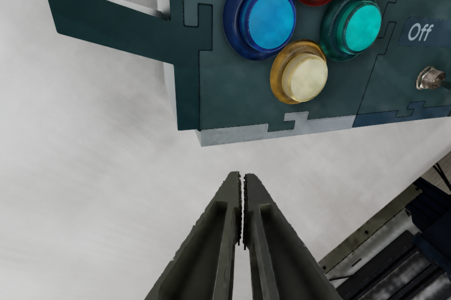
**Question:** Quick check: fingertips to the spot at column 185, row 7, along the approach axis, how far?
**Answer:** 3.3 centimetres

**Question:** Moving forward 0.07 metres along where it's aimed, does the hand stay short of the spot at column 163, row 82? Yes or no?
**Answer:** Yes

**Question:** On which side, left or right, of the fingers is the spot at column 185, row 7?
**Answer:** Left

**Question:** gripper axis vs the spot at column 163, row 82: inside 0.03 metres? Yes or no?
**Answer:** No

